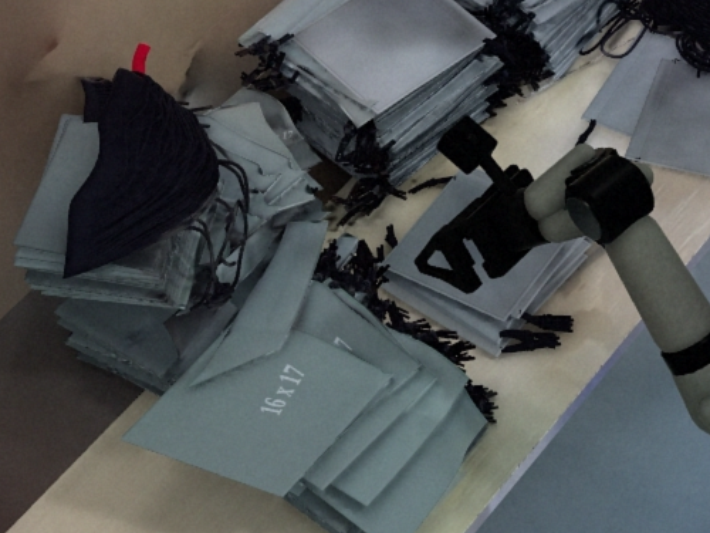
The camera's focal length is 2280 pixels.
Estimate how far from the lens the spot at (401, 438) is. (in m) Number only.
2.30
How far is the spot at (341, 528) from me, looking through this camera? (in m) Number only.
2.28
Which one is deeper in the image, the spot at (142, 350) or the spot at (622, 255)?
spot at (142, 350)
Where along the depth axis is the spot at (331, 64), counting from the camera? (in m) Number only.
2.53
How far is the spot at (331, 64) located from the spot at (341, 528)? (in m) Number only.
0.55
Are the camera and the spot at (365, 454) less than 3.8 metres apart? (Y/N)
Y.
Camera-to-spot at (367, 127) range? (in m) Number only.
2.51
